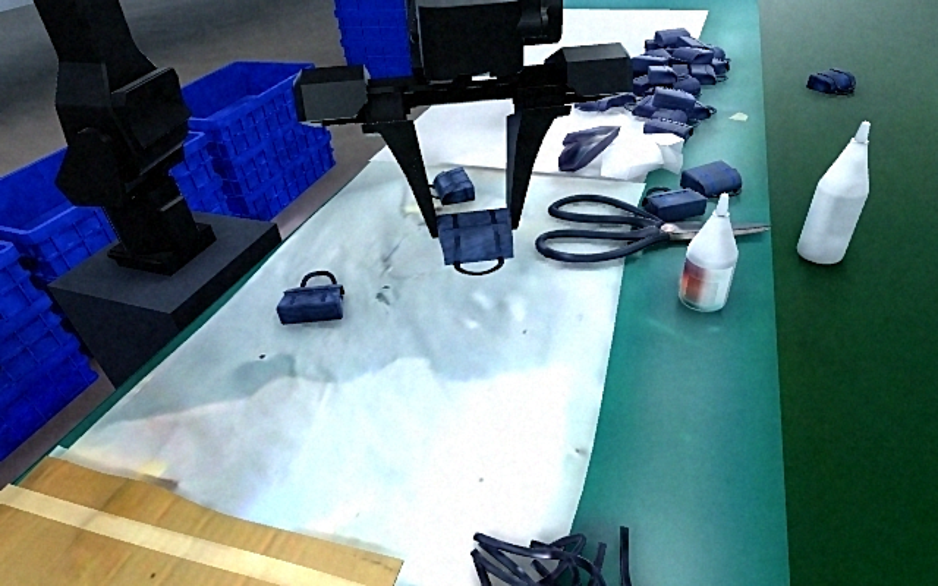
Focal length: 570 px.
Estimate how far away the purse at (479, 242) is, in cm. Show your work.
Physical size ≈ 4.2 cm
Endpoints: (441, 246), (512, 239)
Size in pixels = √((512 - 441)² + (246 - 239)²) = 71 px
Depth = focal length × physical size / size in pixels = 570 × 4.2 / 71 = 33.7 cm
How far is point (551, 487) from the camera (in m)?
0.30
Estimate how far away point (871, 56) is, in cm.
78.6
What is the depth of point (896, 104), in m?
0.65
